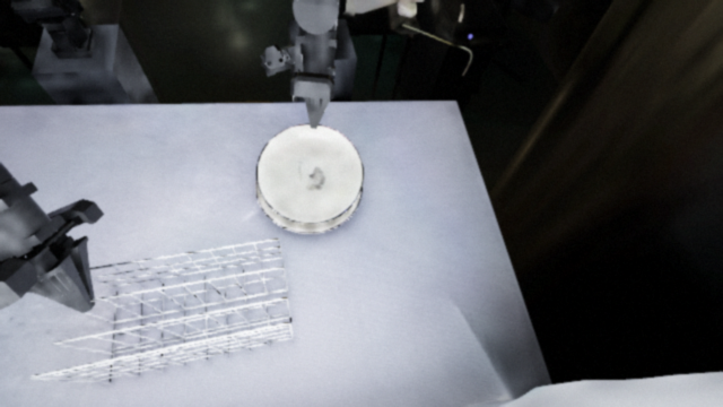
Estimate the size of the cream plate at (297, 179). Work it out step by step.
True span ≈ 17.8 cm
Edge pixels: (256, 174), (363, 174)
Span in pixels = 363 - 256 = 107 px
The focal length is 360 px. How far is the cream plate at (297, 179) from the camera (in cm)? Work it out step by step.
Distance = focal length · true span / span in pixels = 360 · 17.8 / 107 = 59.9 cm
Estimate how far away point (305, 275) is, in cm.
56.2
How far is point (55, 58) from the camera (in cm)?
70.9
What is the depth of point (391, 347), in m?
0.527
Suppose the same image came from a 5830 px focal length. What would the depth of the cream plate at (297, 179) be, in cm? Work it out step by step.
Distance = focal length · true span / span in pixels = 5830 · 17.8 / 107 = 969.9 cm
